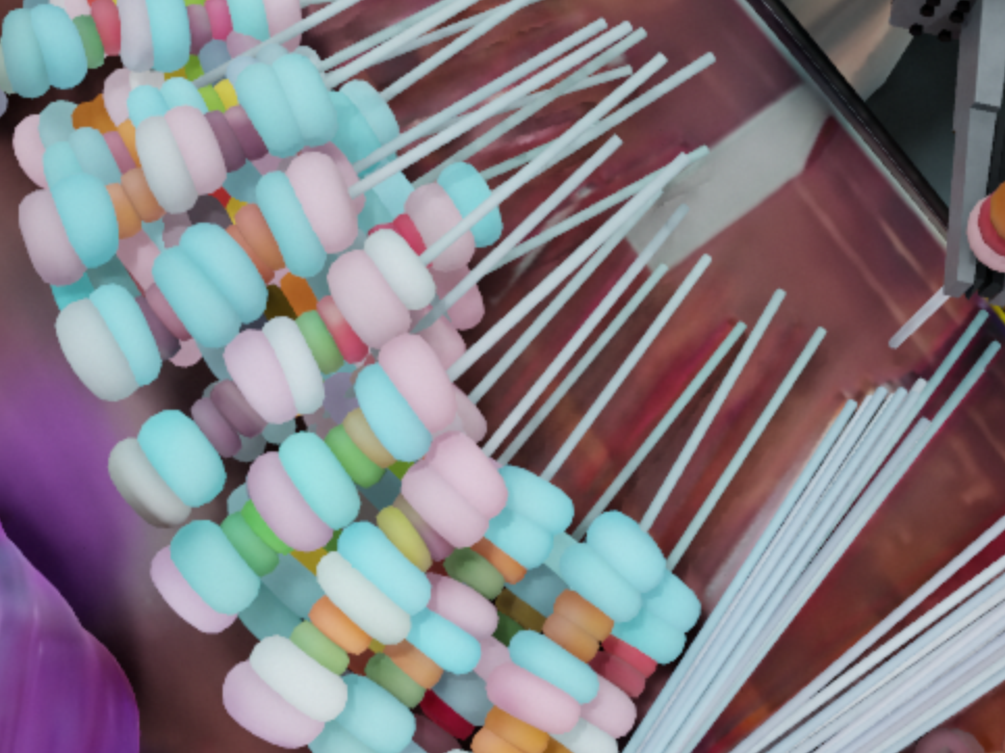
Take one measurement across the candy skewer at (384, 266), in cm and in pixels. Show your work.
Physical span ≈ 2.3 cm
Edges: (364, 242), (420, 307)
Apparent span = √((420 − 364)² + (307 − 242)²) = 86 px
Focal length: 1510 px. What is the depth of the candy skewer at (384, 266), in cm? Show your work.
Distance = focal length × physical span ÷ apparent span = 1510 × 2.3 ÷ 86 = 40.4 cm
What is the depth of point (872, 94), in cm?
122.0
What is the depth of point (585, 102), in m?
0.51
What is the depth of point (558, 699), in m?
0.41
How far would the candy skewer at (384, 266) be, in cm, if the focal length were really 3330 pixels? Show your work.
Distance = focal length × physical span ÷ apparent span = 3330 × 2.3 ÷ 86 = 89.1 cm
